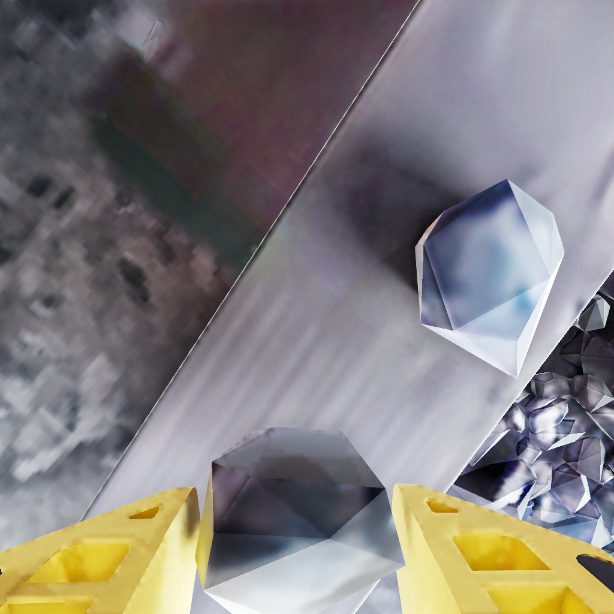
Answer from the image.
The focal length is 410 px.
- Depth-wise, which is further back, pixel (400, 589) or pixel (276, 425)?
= pixel (276, 425)
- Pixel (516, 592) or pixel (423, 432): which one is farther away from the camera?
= pixel (423, 432)
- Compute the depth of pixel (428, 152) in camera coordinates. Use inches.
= 4.0
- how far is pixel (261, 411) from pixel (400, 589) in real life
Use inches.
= 2.0
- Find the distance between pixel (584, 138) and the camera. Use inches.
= 4.0
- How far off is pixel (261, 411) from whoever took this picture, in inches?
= 4.3
